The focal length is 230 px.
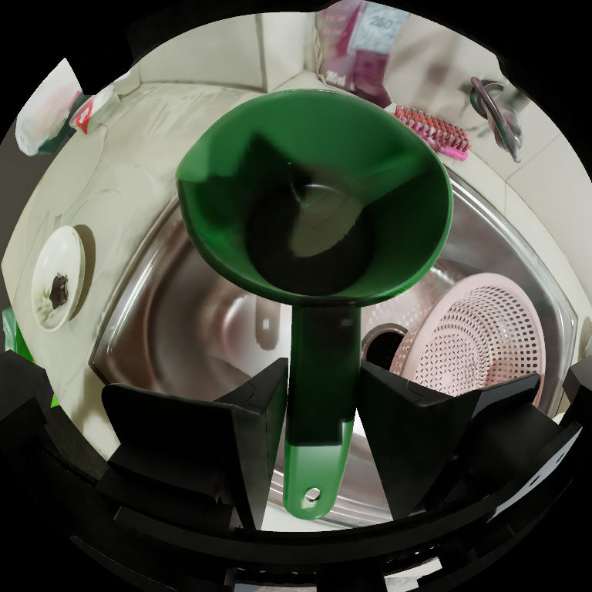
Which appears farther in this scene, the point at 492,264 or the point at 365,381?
the point at 492,264

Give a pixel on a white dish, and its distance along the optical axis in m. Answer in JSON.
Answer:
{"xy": [56, 262], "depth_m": 0.167}

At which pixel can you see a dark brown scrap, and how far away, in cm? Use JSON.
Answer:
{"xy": [57, 299], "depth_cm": 15.3}

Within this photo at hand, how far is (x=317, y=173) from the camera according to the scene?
0.193 meters

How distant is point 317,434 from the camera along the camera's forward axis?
3.17 inches

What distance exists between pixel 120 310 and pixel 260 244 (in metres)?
0.146

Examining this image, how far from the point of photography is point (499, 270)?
0.233m

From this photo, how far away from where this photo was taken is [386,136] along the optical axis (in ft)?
0.420

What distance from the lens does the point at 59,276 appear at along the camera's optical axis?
0.167m

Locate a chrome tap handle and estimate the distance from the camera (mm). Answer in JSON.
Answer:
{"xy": [511, 151], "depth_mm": 88}

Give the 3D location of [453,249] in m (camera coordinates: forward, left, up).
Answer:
(0.267, -0.223, 0.066)

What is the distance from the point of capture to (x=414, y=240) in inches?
4.98

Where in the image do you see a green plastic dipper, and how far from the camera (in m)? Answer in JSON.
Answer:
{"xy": [335, 182], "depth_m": 0.200}

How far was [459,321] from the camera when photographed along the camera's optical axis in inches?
11.34

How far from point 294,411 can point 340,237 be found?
15.7 cm

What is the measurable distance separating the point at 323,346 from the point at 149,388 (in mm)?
171

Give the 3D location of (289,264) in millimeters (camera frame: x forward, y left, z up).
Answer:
(194, 6, 27)

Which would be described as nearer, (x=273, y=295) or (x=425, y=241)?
(x=273, y=295)

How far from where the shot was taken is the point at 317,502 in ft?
0.259

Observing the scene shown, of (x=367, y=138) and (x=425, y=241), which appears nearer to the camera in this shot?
(x=425, y=241)

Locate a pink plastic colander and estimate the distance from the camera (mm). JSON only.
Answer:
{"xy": [422, 331], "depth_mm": 187}

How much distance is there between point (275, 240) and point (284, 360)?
0.128 meters
